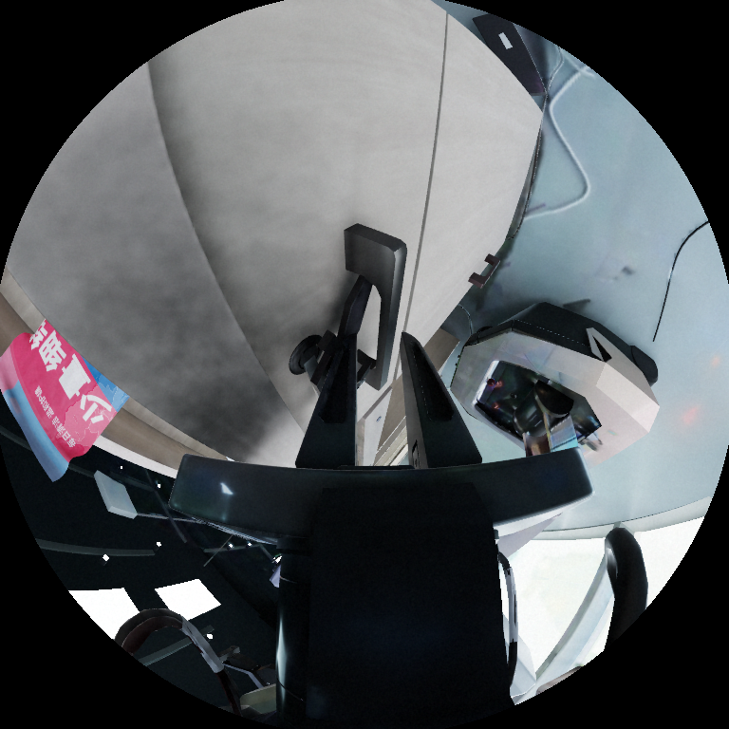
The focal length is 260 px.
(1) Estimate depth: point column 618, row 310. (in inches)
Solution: Approximately 17.5 inches
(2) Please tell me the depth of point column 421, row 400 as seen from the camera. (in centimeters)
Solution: Approximately 8.3 centimeters
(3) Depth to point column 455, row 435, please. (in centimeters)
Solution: Approximately 7.1 centimeters
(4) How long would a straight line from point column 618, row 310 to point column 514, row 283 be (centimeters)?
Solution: Approximately 33.7 centimeters
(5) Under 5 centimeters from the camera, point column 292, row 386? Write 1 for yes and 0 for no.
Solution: 0
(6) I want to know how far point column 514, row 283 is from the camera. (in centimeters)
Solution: Approximately 65.8 centimeters
